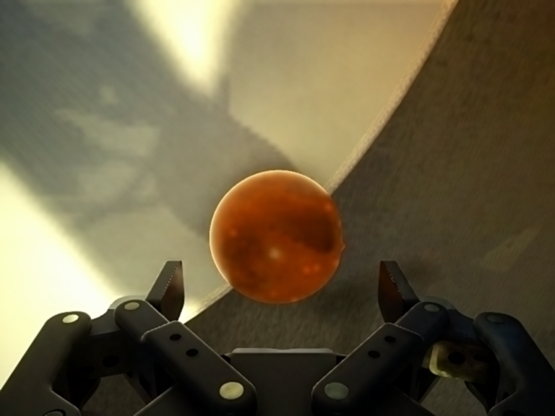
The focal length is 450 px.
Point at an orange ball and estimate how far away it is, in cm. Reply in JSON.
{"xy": [251, 235], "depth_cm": 20.9}
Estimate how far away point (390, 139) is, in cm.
132.9
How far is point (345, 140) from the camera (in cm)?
26.2
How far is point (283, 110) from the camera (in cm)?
25.6
